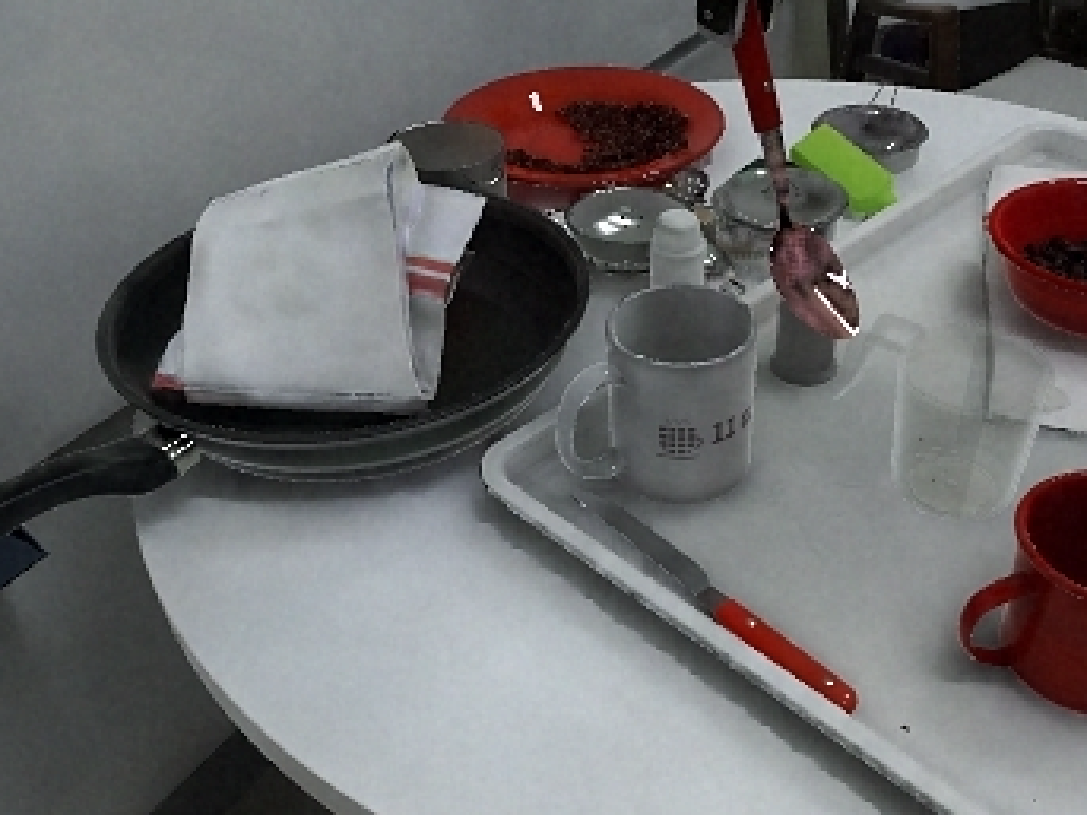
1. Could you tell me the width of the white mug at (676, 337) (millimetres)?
around 103 mm
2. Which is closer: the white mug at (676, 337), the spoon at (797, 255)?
the spoon
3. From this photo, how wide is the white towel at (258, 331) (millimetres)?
around 170 mm
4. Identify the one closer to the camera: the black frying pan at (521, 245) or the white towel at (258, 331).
the white towel
